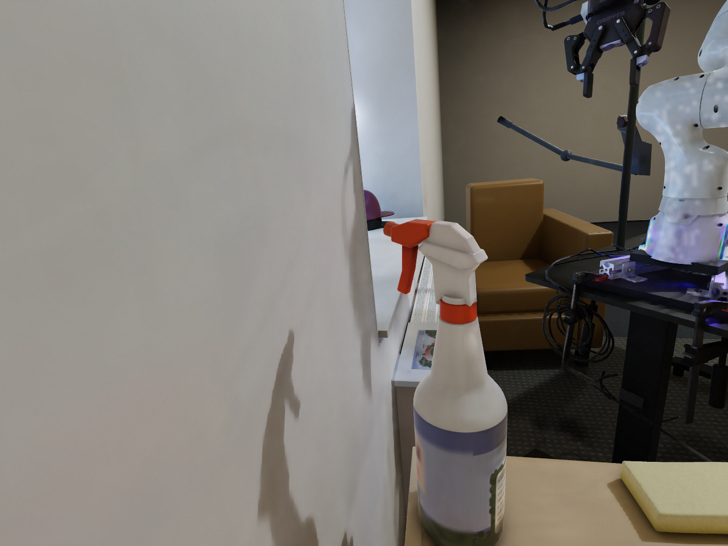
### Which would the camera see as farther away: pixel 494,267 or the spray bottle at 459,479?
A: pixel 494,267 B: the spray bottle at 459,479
A

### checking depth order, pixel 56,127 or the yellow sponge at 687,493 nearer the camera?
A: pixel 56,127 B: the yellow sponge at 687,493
A

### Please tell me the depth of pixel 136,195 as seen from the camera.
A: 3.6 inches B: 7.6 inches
B

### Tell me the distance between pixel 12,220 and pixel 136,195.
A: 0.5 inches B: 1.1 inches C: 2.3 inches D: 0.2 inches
C

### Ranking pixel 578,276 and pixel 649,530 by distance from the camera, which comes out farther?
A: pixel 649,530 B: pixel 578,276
B

